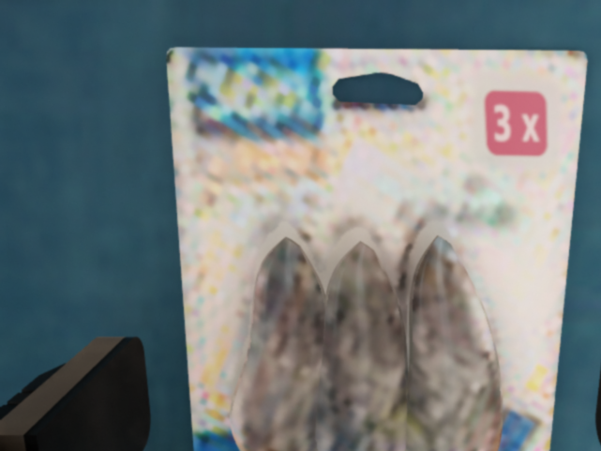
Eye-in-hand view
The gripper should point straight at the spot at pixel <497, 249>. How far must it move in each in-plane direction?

right 4.2 centimetres and up 0.6 centimetres

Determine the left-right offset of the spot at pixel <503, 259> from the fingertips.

right 4.4 centimetres

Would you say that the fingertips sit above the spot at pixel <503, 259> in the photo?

no

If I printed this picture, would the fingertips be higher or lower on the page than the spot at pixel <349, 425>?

higher

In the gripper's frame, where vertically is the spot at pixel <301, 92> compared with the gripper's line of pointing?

up 5.5 centimetres

